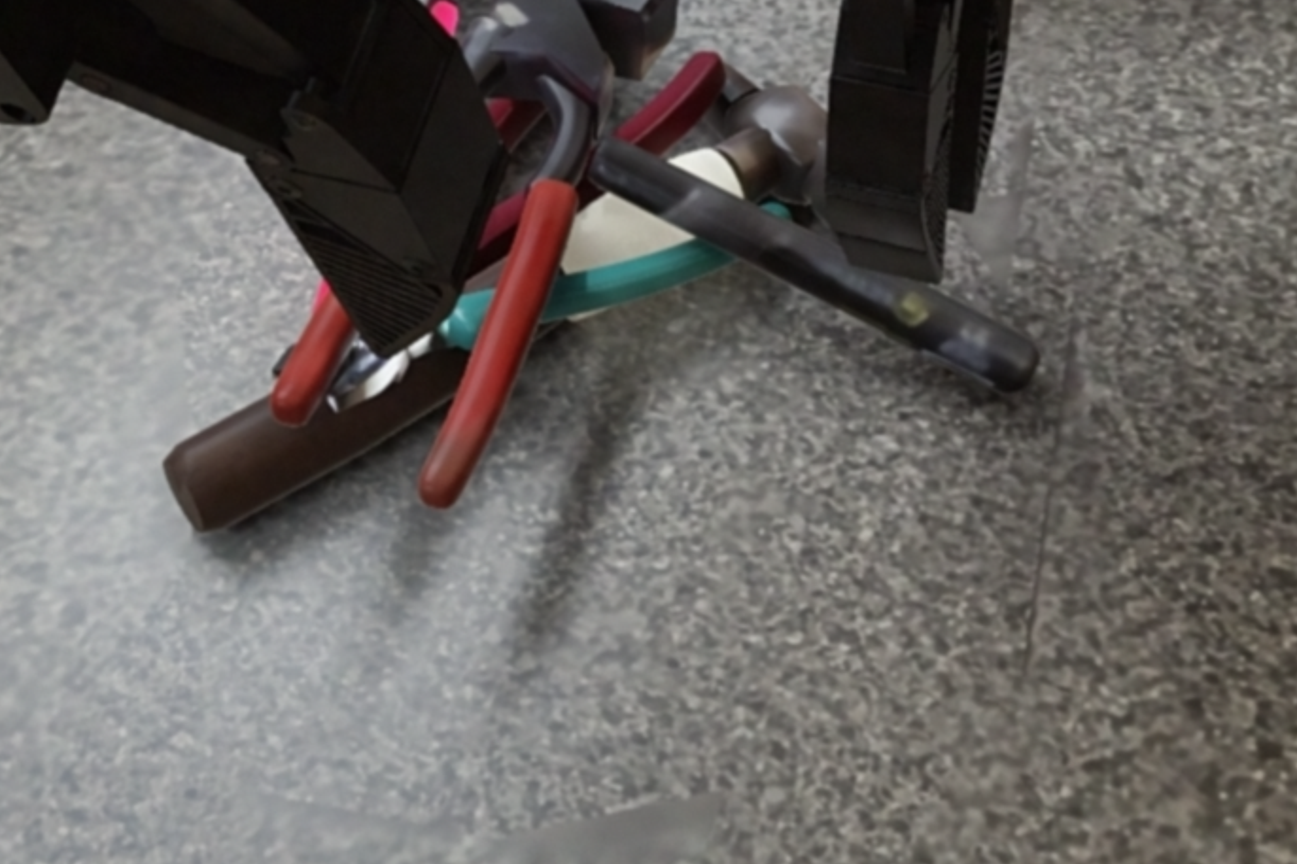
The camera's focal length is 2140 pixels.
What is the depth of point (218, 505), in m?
0.59
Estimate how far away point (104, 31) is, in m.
0.30
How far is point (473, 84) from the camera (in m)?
0.32
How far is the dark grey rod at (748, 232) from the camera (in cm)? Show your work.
Real size ~ 14.1 cm
Edges: (593, 155), (1031, 374)
Apparent size = sqrt((1031 - 593)**2 + (374 - 155)**2) = 490 px
Depth = focal length * real size / apparent size = 2140 * 14.1 / 490 = 61.6 cm
